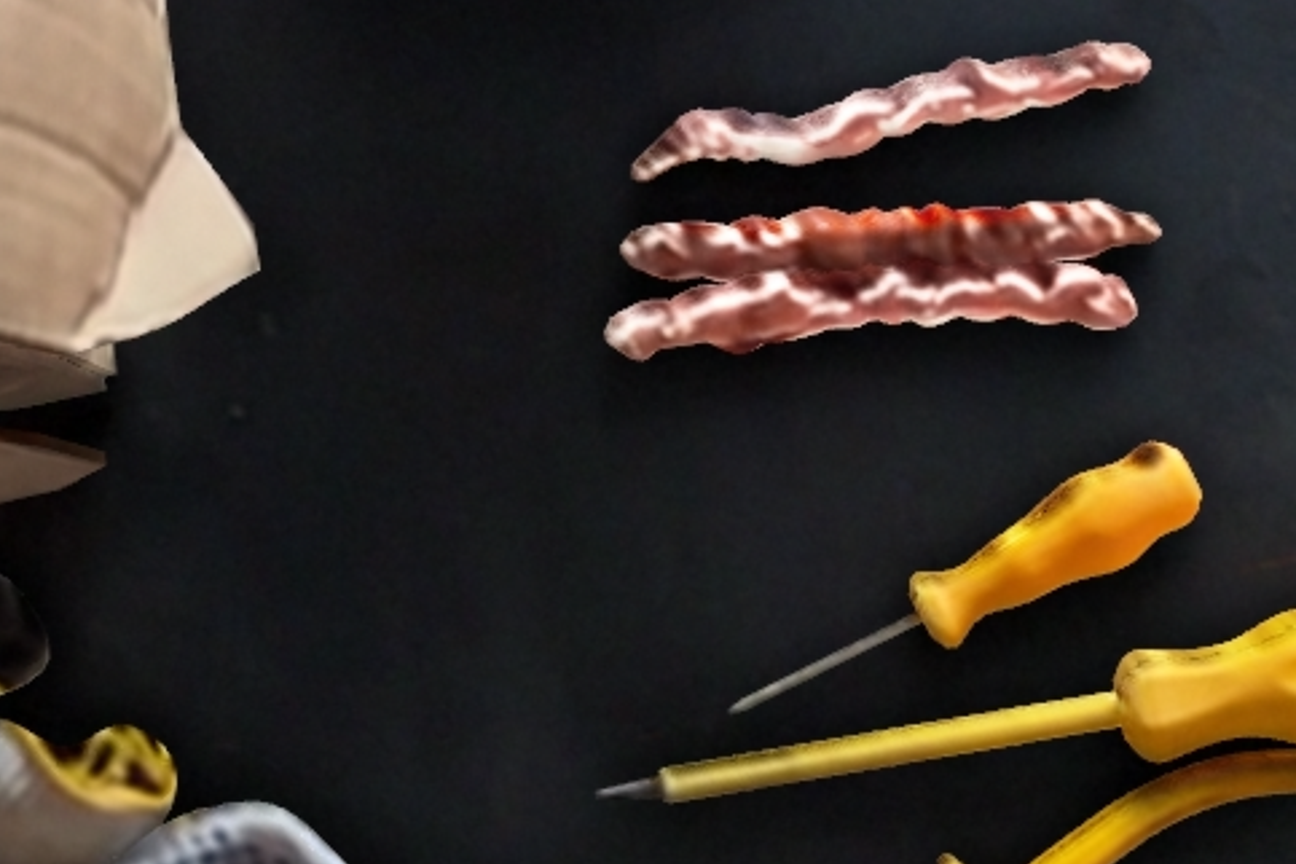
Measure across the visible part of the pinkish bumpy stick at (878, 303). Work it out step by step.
Real size ≈ 12.9 cm
Edge pixels: (609, 321), (1126, 287)
Size in the image = √((1126 - 609)² + (321 - 287)²) = 518 px
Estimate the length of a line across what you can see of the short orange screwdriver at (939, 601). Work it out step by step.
Real size ≈ 12.5 cm
Edge pixels: (735, 704), (1193, 475)
Size in the image = √((1193 - 735)² + (704 - 475)²) = 512 px
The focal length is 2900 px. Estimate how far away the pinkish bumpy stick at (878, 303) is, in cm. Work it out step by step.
Depth = focal length · real size / size in the image = 2900 · 12.9 / 518 = 72.2 cm
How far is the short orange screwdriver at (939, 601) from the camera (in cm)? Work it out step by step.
Depth = focal length · real size / size in the image = 2900 · 12.5 / 512 = 70.8 cm
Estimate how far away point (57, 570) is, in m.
0.72
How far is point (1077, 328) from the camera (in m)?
0.73
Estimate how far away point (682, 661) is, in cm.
71.8
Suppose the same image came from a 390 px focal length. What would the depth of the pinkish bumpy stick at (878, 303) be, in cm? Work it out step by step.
Depth = focal length · real size / size in the image = 390 · 12.9 / 518 = 9.7 cm
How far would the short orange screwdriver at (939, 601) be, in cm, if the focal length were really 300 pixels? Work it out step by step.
Depth = focal length · real size / size in the image = 300 · 12.5 / 512 = 7.3 cm
